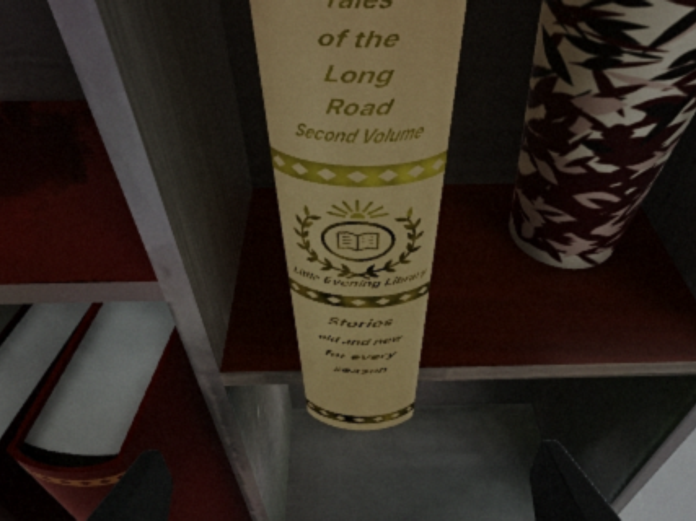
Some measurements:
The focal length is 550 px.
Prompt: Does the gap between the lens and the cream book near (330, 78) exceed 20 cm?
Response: no

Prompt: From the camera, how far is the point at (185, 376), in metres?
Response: 0.299 m

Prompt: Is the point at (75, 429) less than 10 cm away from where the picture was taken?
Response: no

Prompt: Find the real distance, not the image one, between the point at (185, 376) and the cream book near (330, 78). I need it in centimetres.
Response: 22.1 cm

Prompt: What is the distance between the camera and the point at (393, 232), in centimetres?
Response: 15.6 cm

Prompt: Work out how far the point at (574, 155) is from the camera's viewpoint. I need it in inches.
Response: 9.8 in

